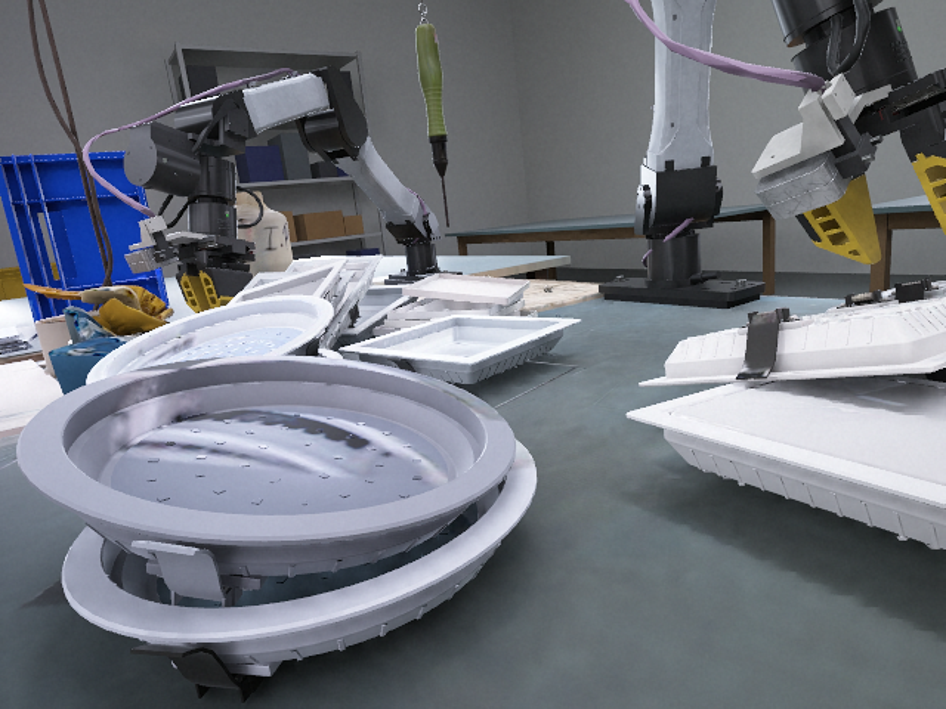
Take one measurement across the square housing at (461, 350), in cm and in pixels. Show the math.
Real span ≈ 17.6 cm
Opposite edges: (338, 350), (552, 350)
Span in pixels = 552 - 338 = 214 px
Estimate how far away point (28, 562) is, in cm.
27.7
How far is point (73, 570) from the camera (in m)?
0.198
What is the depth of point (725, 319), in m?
0.609
